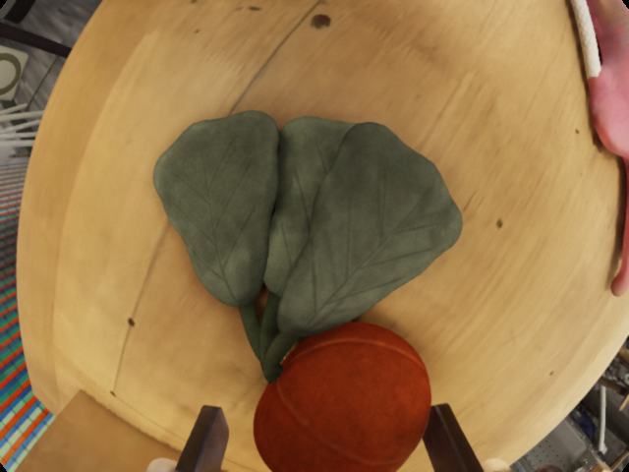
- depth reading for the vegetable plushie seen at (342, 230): 3.1in
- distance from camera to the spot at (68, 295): 5.2in
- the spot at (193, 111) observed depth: 4.2in
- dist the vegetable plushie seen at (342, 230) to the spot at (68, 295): 7.9in
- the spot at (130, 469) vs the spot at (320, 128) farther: The spot at (130, 469)
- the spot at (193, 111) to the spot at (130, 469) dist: 10.8in
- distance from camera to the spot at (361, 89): 4.1in
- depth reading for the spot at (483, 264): 4.8in
